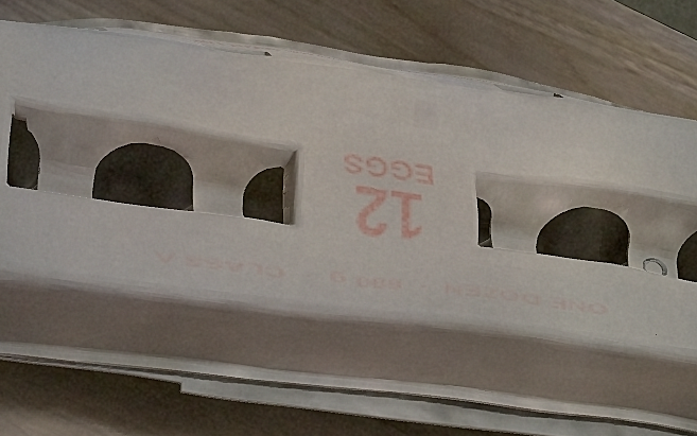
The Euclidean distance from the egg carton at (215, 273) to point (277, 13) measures 6 in.
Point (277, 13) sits 30 in from the camera.
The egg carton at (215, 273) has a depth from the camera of 25 in.
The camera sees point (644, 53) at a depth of 32 in.
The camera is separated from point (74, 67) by 26 in.
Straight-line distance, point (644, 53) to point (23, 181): 10 in.
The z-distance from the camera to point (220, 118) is 26 in.
